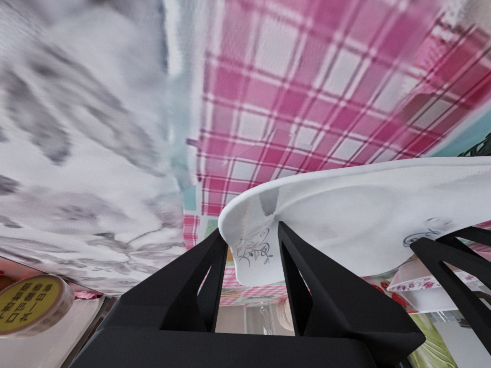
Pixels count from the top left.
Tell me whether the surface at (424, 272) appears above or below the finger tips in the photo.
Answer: below
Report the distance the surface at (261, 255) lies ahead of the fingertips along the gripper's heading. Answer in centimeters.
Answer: 0.6 cm
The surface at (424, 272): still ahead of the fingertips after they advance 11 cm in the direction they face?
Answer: no
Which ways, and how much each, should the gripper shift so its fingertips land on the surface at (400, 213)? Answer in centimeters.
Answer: 11.6 cm right, 1.3 cm up and 0.7 cm forward
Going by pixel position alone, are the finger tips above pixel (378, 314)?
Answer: yes
